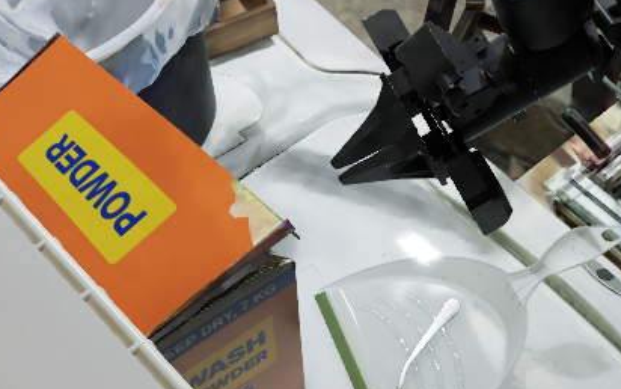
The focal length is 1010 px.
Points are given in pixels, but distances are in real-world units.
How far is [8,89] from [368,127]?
12.93 inches

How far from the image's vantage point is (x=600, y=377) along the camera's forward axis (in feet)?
3.319

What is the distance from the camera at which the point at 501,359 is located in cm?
102.8

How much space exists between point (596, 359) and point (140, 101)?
20.88 inches

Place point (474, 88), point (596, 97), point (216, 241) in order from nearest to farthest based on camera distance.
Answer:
point (474, 88), point (216, 241), point (596, 97)

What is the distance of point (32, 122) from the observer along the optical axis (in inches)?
33.56

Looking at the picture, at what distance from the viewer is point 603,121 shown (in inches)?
53.54

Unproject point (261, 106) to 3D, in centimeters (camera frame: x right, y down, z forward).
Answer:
(-6.0, -10.8, 123.4)

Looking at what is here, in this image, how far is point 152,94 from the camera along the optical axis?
1029 millimetres

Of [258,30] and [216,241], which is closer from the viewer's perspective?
[216,241]

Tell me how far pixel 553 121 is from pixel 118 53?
1.639 m

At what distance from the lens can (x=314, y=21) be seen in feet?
4.545

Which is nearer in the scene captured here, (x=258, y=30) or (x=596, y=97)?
(x=258, y=30)

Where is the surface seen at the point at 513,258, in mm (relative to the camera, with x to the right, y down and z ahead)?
(225, 71, 1124)

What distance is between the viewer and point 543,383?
1011 mm

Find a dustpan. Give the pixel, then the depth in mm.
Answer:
[380,309], 1066 mm

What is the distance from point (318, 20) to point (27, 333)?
1138 millimetres

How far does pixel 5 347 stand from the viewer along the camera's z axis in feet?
0.969
